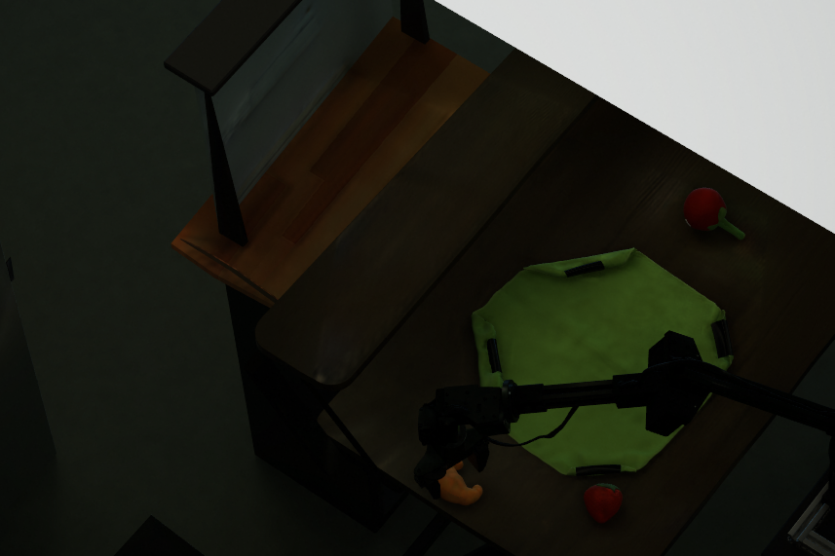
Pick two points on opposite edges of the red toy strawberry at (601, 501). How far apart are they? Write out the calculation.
Real span ≈ 4.4 cm
Edges: (589, 513), (616, 487)
Span in the image = √((616 − 589)² + (513 − 487)²) = 37 px
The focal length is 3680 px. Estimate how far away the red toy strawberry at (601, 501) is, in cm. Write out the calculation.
Distance = focal length × real span / span in the image = 3680 × 4.4 / 37 = 437.6 cm
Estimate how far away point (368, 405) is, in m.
4.417
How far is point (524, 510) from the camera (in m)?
4.326
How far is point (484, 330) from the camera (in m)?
4.450
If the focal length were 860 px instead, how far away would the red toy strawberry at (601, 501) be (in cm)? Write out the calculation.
Distance = focal length × real span / span in the image = 860 × 4.4 / 37 = 102.3 cm
